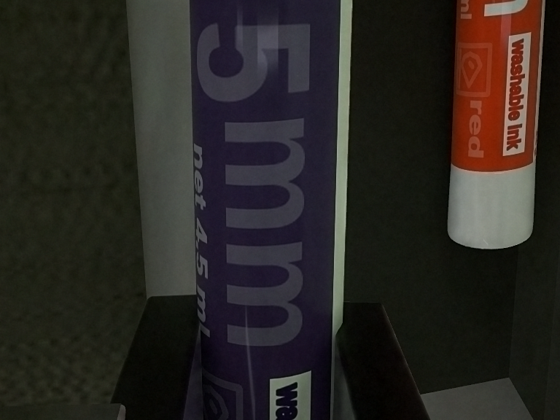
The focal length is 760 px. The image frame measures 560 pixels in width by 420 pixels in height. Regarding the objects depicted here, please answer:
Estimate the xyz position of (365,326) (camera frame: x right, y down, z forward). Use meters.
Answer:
(0.010, 0.013, 0.087)

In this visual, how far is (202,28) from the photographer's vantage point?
0.075 m

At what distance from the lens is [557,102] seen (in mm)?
156

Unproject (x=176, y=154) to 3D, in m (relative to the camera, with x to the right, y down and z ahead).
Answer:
(-0.096, -0.051, 0.703)

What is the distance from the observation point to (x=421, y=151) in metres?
0.161

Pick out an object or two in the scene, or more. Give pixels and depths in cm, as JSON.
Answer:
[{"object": "red marker", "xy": [507, 102], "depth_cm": 14.1}]

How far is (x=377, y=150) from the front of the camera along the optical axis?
158 mm

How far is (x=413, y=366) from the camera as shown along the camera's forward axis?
0.574 ft

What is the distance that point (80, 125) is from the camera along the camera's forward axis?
3.303 feet

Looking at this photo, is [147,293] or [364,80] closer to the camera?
[364,80]

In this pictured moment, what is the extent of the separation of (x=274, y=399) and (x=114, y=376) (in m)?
1.085

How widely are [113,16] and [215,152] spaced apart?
0.961 meters

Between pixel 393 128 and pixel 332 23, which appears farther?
pixel 393 128

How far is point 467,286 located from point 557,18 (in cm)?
6.0

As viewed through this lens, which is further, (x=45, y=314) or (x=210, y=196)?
(x=45, y=314)

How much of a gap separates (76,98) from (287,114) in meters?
0.970

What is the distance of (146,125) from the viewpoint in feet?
2.940

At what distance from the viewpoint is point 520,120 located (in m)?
0.143
